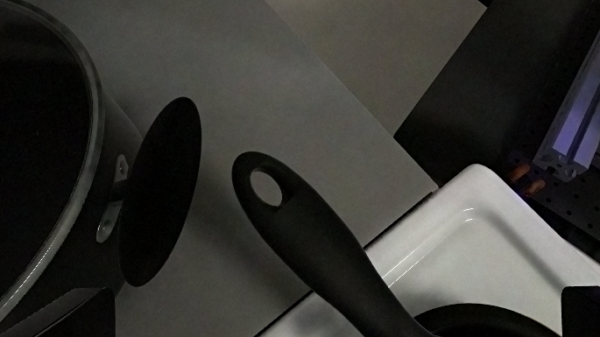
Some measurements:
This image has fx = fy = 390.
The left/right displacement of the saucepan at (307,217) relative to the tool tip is 0.01 m to the left.
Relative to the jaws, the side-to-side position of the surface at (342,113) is 0.01 m to the right.
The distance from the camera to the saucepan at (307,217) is 0.18 m.
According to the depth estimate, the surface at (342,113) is 0.33 m from the camera.
